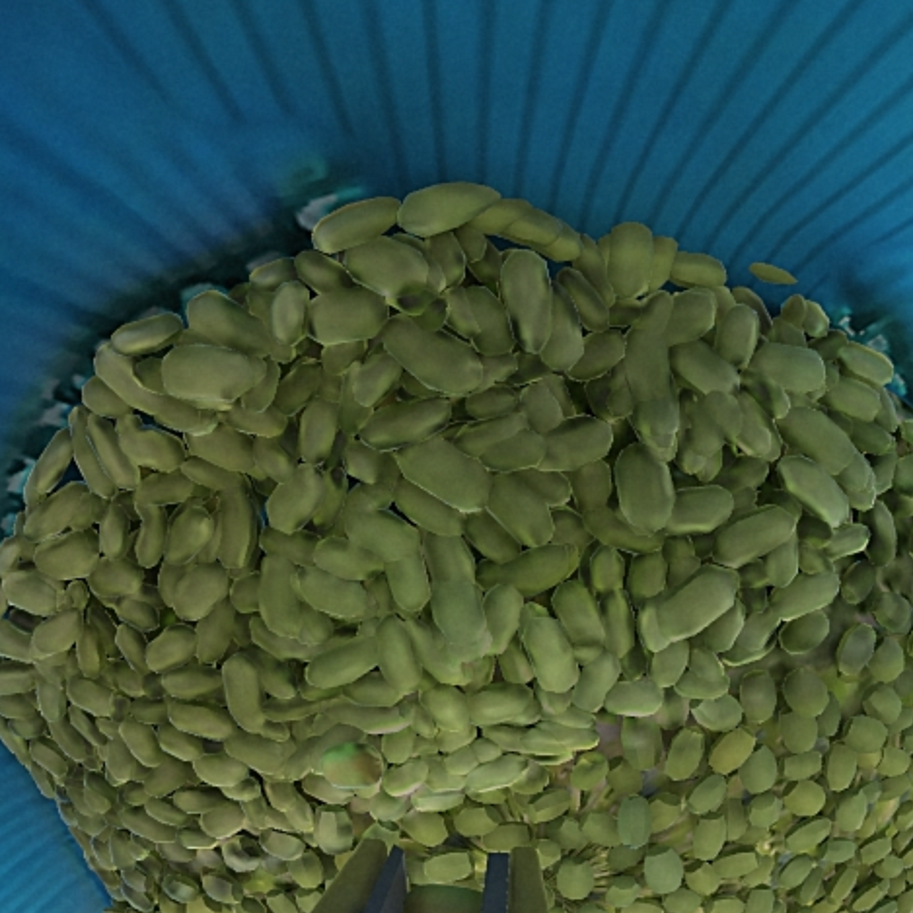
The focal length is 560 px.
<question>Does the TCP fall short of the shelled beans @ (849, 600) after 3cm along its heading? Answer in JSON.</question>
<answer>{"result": true}</answer>
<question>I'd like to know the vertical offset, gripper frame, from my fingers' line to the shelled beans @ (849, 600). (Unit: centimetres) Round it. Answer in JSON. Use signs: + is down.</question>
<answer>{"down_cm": -4}</answer>
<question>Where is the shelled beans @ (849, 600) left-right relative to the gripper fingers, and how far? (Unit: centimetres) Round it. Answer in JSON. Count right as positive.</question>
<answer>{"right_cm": 9}</answer>
